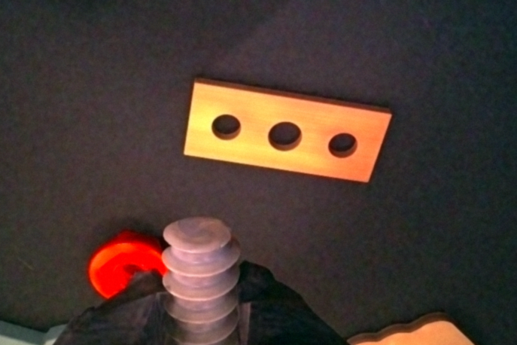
How far in front of the tool tip does the short strip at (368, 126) sit along the approach axis, ignoring sideways offset?
[a] 6.6 centimeters [b] 12.9 centimeters [c] 3.4 centimeters
b
From the wrist camera, does the short strip show up left or right of the gripper?
[a] right [b] left
a
